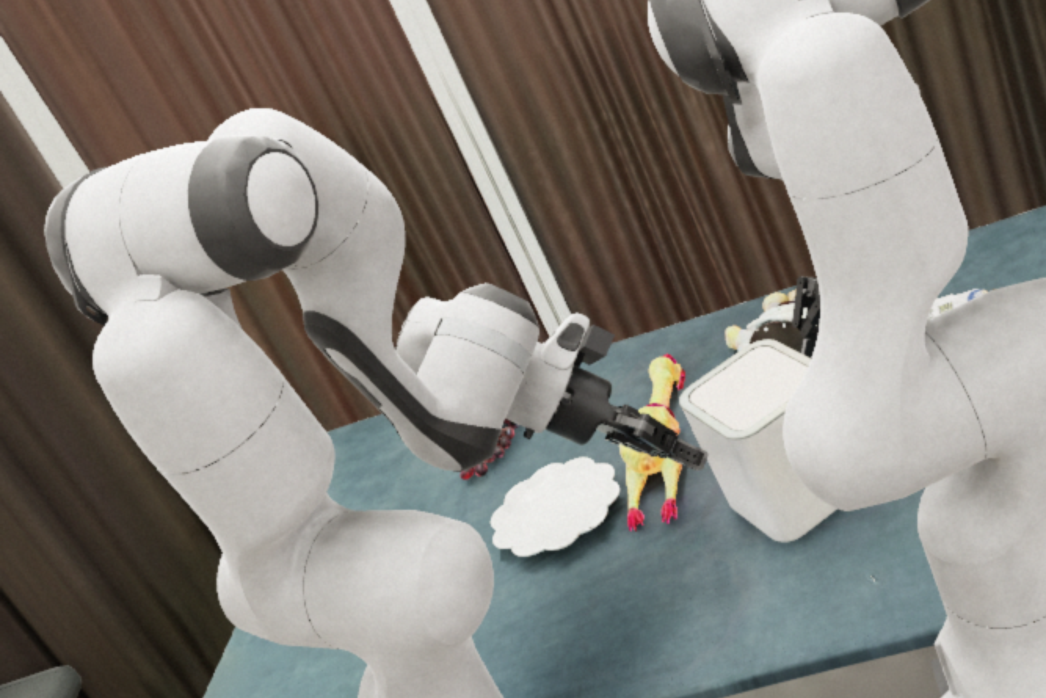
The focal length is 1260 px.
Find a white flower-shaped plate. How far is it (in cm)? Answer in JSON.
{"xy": [566, 505], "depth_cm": 158.7}
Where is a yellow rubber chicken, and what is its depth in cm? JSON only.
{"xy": [639, 461], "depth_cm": 153.6}
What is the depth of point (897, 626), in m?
1.227
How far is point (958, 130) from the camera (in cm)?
184.6
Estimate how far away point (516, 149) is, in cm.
189.9
